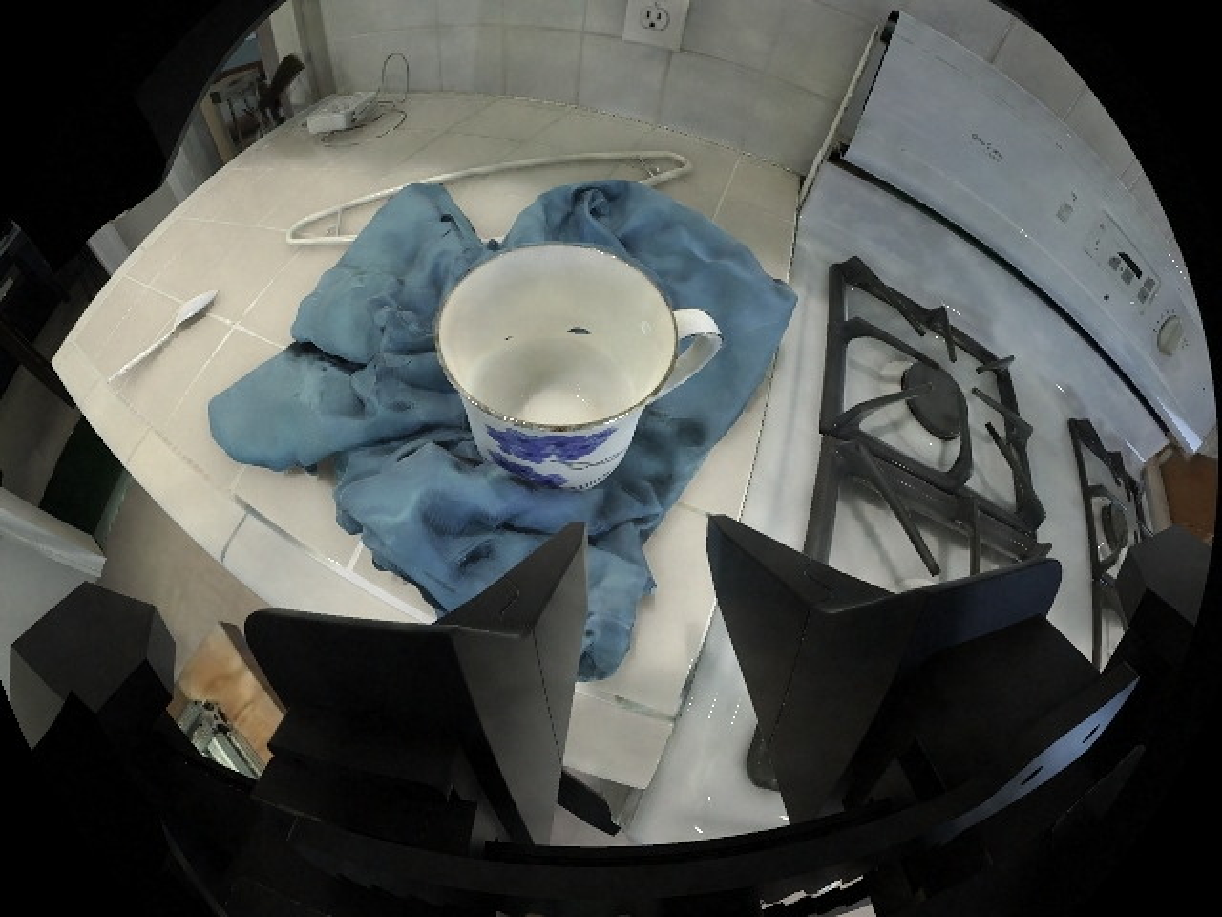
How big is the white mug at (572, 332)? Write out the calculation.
Physical size ~ 10.0 cm
Opposite edges: (475, 443), (632, 265)
Size in pixels = sqrt((632 - 475)**2 + (443 - 265)**2) = 237 px
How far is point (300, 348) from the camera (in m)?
0.243
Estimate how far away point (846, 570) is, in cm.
27.6
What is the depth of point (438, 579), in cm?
16.3
